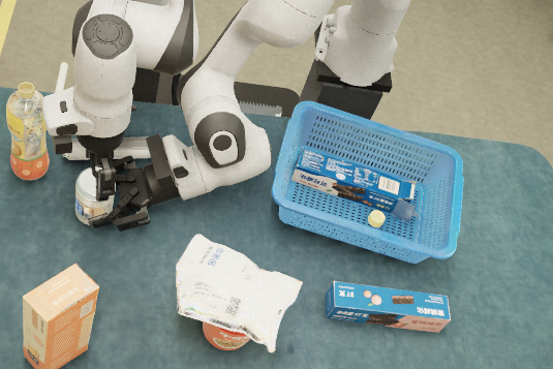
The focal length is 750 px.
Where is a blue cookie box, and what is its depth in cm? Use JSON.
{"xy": [343, 308], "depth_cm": 130.7}
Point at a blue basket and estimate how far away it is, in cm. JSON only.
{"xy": [444, 178], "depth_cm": 150.4}
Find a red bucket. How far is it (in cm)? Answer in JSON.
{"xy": [233, 343], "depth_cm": 122.9}
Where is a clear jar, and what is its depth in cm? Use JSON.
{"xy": [86, 214], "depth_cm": 132.2}
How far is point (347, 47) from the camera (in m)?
1.63
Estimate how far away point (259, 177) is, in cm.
149.5
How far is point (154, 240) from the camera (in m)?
1.36
